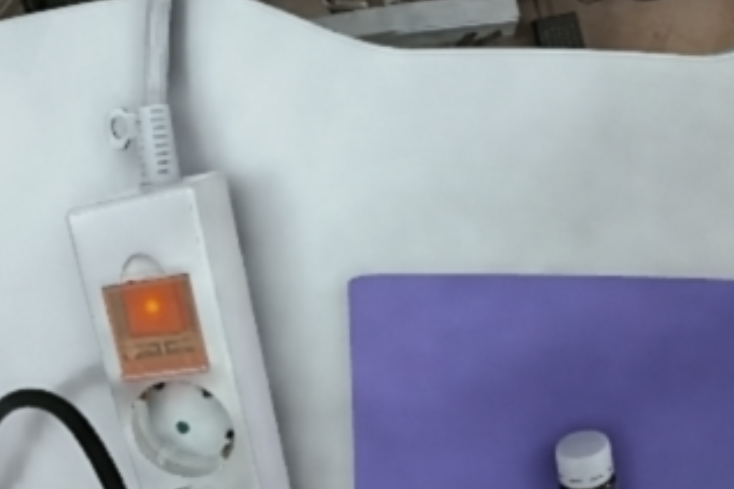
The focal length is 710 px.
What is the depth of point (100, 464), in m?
0.209
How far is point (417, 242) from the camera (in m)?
0.254
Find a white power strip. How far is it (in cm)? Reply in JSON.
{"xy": [160, 232], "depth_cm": 22.7}
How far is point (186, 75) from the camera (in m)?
0.248
